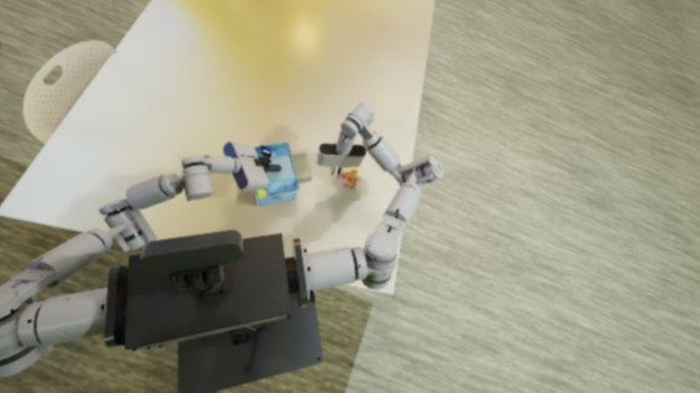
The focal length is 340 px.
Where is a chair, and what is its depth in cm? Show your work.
Location: (108, 48)
Edge pixels: (27, 126), (94, 40)
Size in the image = √((94 - 27)² + (126 - 40)²) = 109 px
True size ≈ 38.1 cm
Depth = focal length · true size / size in the image = 340 · 38.1 / 109 = 118.8 cm
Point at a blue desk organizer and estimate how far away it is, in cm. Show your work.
Location: (298, 167)
Edge pixels: (275, 144), (287, 201)
Size in the image = √((287 - 275)² + (201 - 144)²) = 58 px
True size ≈ 21.7 cm
Depth = focal length · true size / size in the image = 340 · 21.7 / 58 = 127.2 cm
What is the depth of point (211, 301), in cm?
69.5
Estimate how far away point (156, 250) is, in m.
0.550
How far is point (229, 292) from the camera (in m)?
0.711
